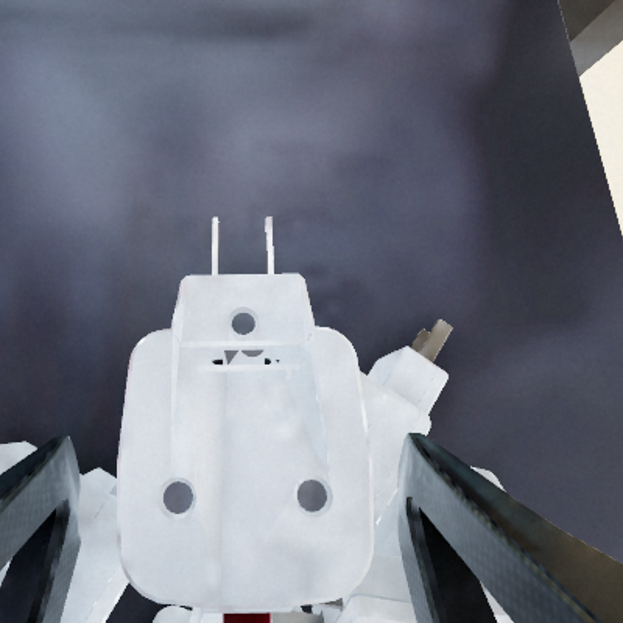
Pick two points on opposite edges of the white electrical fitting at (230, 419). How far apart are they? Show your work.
Actual size ≈ 4.1 cm
Edge pixels: (123, 419), (365, 419)
Size in pixels = 365 - 123 = 242 px
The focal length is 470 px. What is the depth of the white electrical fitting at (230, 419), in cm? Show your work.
Depth = focal length × actual size / size in pixels = 470 × 4.1 / 242 = 8.0 cm
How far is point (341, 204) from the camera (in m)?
0.189
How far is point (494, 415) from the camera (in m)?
0.179
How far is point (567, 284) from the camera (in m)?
0.196
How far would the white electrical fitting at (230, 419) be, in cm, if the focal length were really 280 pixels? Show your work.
Depth = focal length × actual size / size in pixels = 280 × 4.1 / 242 = 4.7 cm
